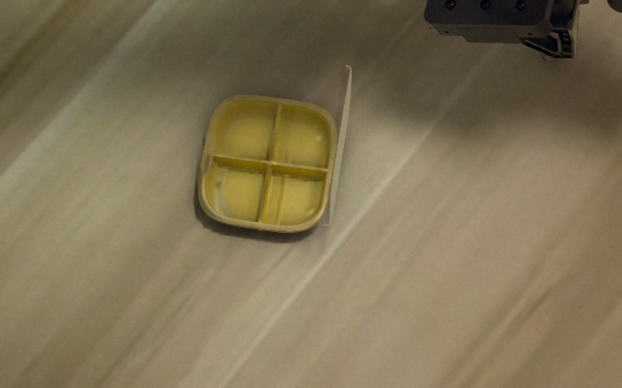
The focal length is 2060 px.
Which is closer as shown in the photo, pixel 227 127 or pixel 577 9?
pixel 577 9

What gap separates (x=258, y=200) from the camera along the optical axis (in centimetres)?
110.2

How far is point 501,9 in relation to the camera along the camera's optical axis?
997 mm

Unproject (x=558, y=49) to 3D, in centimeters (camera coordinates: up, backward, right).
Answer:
(7.6, -107.7, 13.0)

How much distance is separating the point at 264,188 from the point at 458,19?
6.02 inches

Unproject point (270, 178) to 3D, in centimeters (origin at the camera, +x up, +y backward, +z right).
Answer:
(0.8, -110.4, -2.2)

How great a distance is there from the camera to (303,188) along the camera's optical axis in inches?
43.47

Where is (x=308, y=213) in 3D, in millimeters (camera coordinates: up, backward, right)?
(-11, -1099, -1)

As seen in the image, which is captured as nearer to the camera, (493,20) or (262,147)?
(493,20)

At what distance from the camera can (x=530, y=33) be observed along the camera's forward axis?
996 millimetres

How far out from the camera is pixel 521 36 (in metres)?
1.000

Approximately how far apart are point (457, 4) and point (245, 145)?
6.44 inches

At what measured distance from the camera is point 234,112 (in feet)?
3.662

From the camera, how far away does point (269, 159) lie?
1097 mm

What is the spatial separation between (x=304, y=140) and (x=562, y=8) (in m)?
0.178

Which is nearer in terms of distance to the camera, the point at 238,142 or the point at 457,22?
the point at 457,22

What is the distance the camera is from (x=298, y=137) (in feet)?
3.657

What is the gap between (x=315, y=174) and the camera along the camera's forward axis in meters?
1.100

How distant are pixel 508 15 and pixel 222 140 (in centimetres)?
19.6

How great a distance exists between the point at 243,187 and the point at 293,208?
1.17 inches
